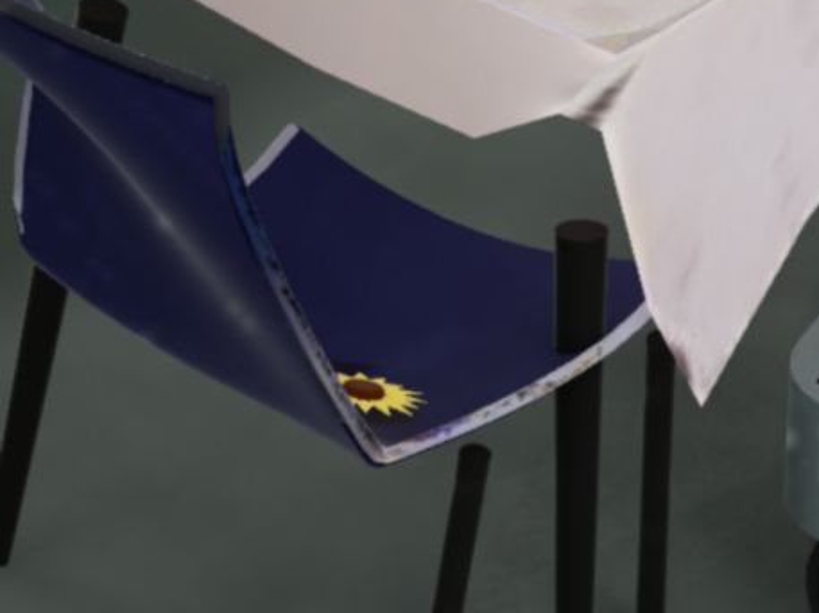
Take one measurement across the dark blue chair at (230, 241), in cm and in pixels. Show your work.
True size ≈ 48.0 cm
Endpoints: (16, 146), (557, 387)
Apparent size = √((557 − 16)² + (387 − 146)²) = 592 px
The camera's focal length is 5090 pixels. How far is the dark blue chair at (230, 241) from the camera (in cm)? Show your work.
Distance = focal length × true size ÷ apparent size = 5090 × 48.0 ÷ 592 = 412.7 cm
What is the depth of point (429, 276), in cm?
421.5
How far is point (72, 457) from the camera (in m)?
4.68
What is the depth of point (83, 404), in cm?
475.7
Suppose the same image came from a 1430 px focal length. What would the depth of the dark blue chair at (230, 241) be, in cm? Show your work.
Distance = focal length × true size ÷ apparent size = 1430 × 48.0 ÷ 592 = 115.9 cm
